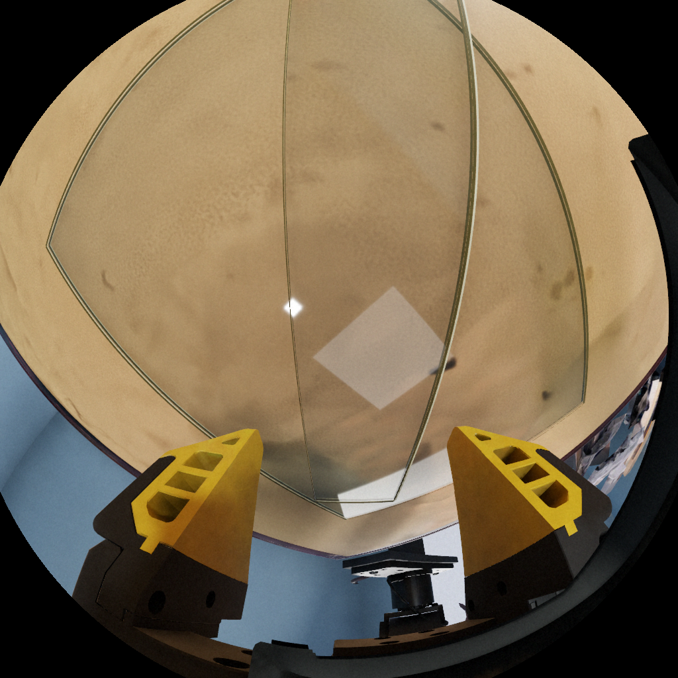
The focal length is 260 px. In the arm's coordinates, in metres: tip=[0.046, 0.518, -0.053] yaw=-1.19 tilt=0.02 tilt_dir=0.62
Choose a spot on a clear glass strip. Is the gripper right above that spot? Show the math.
Clear glass strip: at (396, 83)
Where the gripper would land: (355, 426)
Offset right in the picture: about 0.008 m
Offset up in the picture: about 0.121 m
Picture right, in the arm's axes = (cos(yaw), sin(yaw)) = (cos(-1.19), sin(-1.19)) = (0.372, -0.928)
Picture up, in the arm's axes = (-sin(yaw), cos(yaw)) = (0.928, 0.372)
Move = offset right * picture right + offset up * picture up = 0.008 * (0.372, -0.928) + 0.121 * (0.928, 0.372) = (0.115, 0.038) m
New position = tip + move = (0.046, 0.518) + (0.115, 0.038) = (0.161, 0.556) m
Distance to move = sqrt(0.115^2 + 0.038^2) = 0.121 m
Lined up (within 0.02 m)? 0.121 >= 0.02, so no
